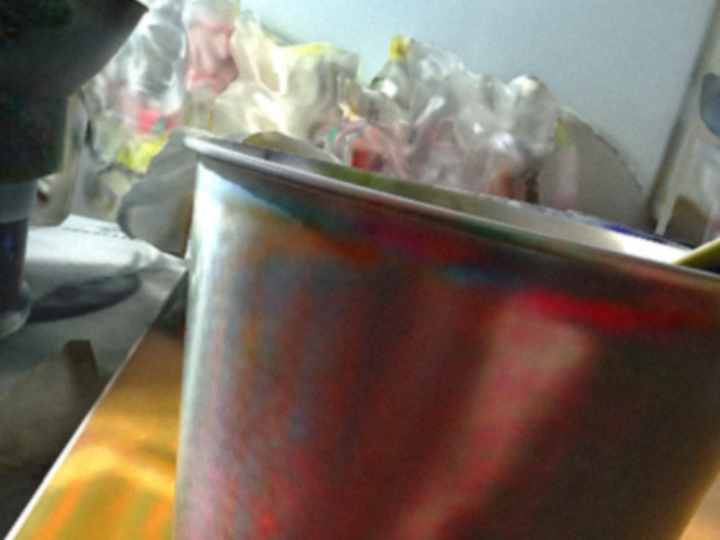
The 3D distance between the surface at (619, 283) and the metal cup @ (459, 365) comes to 2.2 cm.
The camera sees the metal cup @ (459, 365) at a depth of 8.6 cm.
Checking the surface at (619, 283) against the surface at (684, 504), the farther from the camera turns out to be the surface at (684, 504).
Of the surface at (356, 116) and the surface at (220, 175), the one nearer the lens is the surface at (220, 175).
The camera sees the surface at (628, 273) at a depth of 8.2 cm.
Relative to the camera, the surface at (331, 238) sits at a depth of 8.9 cm.
